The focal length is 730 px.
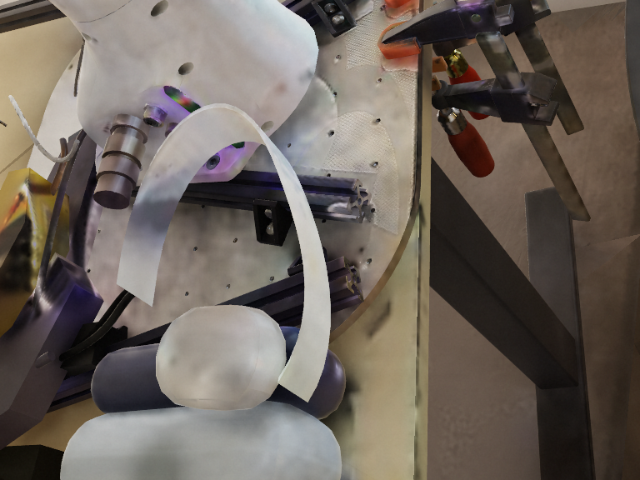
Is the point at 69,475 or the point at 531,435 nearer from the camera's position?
the point at 69,475

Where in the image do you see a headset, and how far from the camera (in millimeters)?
[178,402], 395 millimeters

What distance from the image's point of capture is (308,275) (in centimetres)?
40.0

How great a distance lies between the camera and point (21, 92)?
35.46 inches

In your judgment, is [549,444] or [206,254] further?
[549,444]

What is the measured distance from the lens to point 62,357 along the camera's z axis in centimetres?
55.4

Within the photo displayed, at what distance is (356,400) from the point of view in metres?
0.47

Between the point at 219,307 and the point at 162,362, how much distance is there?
0.144ft

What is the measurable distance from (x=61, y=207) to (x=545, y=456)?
848 mm

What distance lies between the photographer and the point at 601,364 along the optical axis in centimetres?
122.2

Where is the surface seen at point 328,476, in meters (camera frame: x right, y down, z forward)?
(0.005, 0.134, 0.412)

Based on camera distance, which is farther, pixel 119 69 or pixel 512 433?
pixel 512 433

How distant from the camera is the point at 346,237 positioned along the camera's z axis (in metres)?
0.52

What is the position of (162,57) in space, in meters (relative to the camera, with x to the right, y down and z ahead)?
(-0.105, -0.122, 0.488)

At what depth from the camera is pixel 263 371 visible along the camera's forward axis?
0.38m

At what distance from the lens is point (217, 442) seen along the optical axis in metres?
0.40

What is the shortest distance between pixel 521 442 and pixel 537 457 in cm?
3.5

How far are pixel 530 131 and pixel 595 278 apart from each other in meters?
0.77
